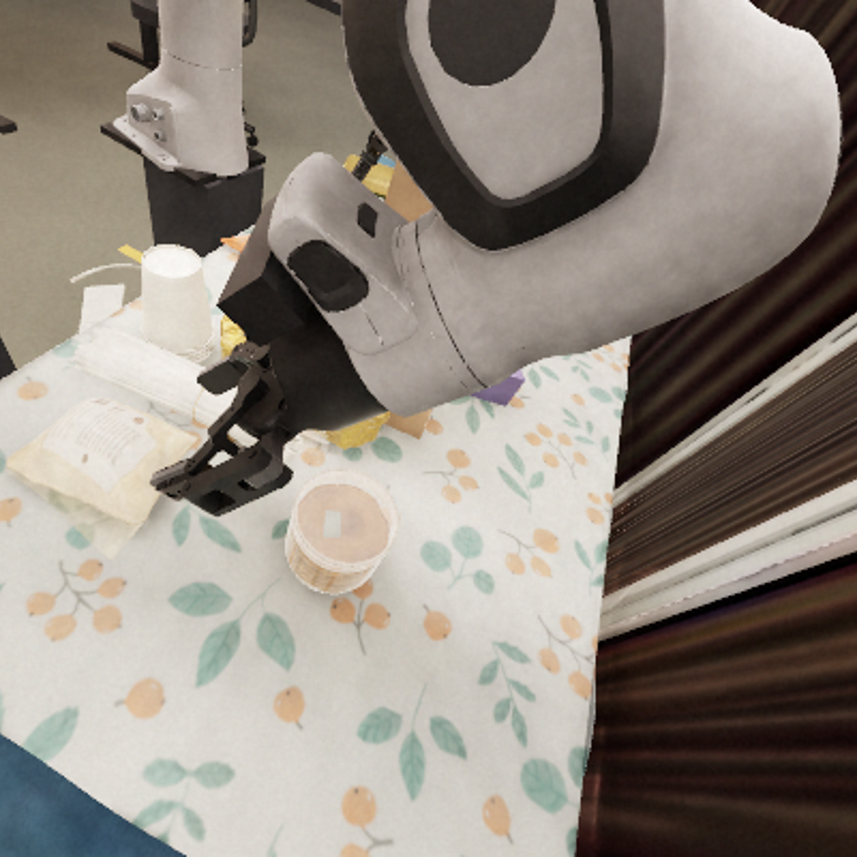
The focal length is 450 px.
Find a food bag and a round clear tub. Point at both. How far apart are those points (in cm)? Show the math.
Food bag: pixel (99, 498), depth ~ 35.3 cm
Round clear tub: pixel (301, 564), depth ~ 35.1 cm
Gap across the image ~ 16.6 cm
Depth gap = 35.3 - 35.1 = 0.2 cm
Distance = sqrt(gap across the image**2 + depth gap**2) = sqrt(16.6**2 + 0.2**2) = 16.6 cm
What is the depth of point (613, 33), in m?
0.11
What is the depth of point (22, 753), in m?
0.27
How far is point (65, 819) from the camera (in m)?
0.26
